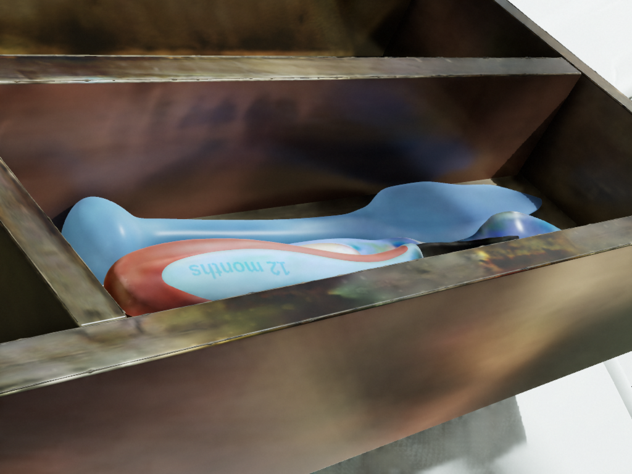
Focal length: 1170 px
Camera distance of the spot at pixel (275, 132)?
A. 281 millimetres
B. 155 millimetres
A.
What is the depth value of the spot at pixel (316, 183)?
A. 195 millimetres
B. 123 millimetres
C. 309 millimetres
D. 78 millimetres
C.
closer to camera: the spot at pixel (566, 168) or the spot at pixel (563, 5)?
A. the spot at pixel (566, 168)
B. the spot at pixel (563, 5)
A.
